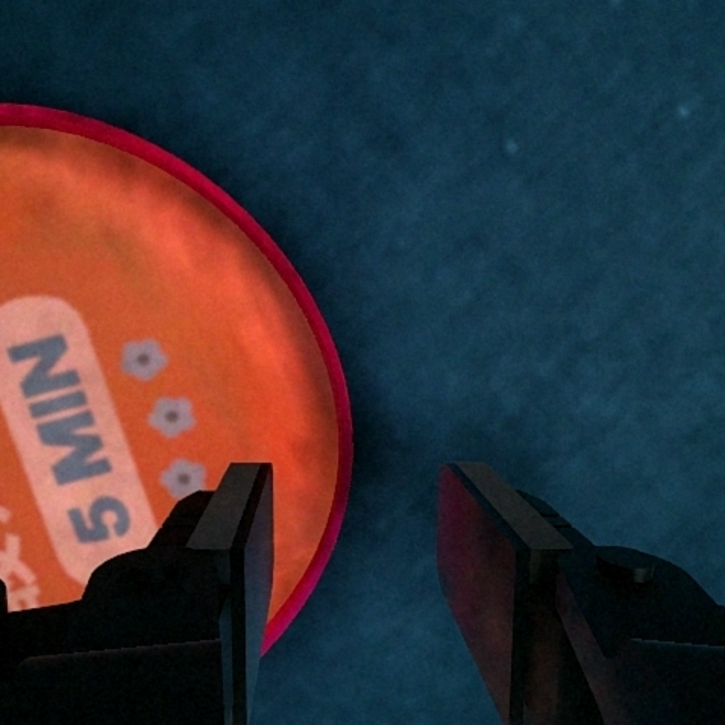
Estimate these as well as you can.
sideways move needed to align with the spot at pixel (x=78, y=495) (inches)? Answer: Left by 1.9 inches.
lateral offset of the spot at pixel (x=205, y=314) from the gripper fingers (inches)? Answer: Left by 1.0 inches.
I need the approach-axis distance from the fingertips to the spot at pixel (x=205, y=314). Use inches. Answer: Approx. 0.5 inches.
